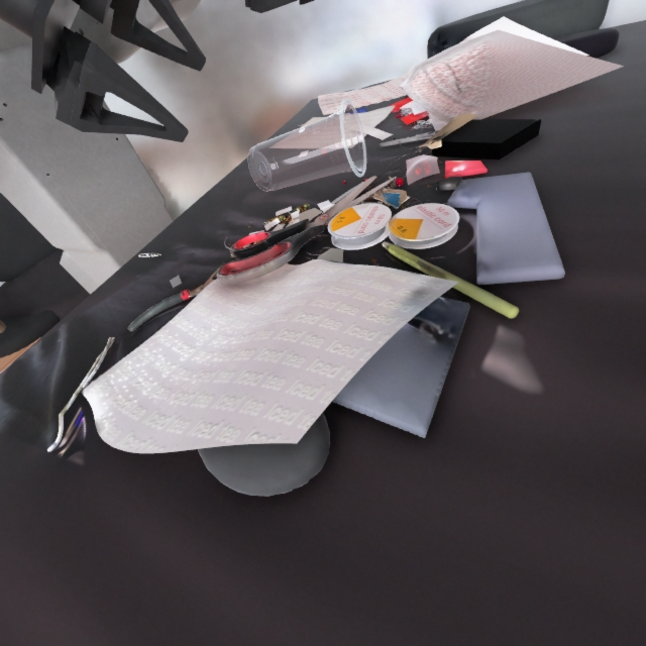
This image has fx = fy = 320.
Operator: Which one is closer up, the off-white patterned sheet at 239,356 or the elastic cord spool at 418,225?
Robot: off-white patterned sheet
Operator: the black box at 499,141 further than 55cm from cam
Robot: no
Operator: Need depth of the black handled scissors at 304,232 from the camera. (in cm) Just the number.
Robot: 32.8
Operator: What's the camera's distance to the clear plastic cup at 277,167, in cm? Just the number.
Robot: 41.9
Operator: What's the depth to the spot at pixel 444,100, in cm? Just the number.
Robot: 50.3
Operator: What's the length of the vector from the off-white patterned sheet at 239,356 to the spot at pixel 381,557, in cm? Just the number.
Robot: 13.7
